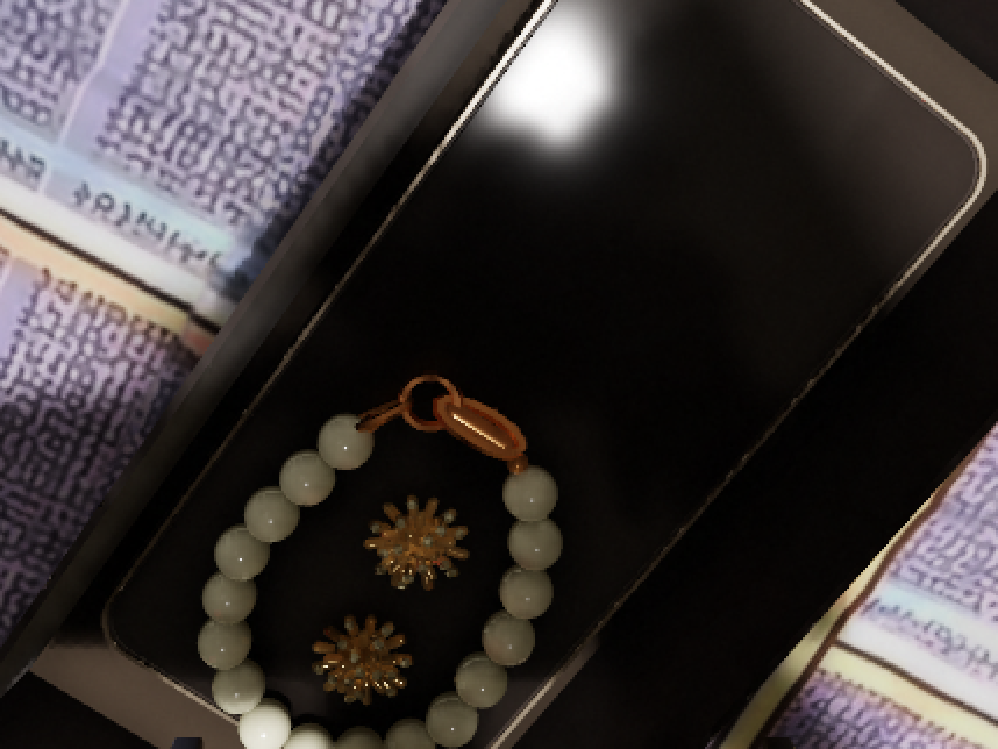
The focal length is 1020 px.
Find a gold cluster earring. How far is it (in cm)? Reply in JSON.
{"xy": [366, 654], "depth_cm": 18.4}
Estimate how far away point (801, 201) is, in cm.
16.7
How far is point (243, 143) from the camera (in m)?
0.180
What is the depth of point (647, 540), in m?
0.182
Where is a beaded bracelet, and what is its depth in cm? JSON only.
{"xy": [457, 717], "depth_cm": 18.2}
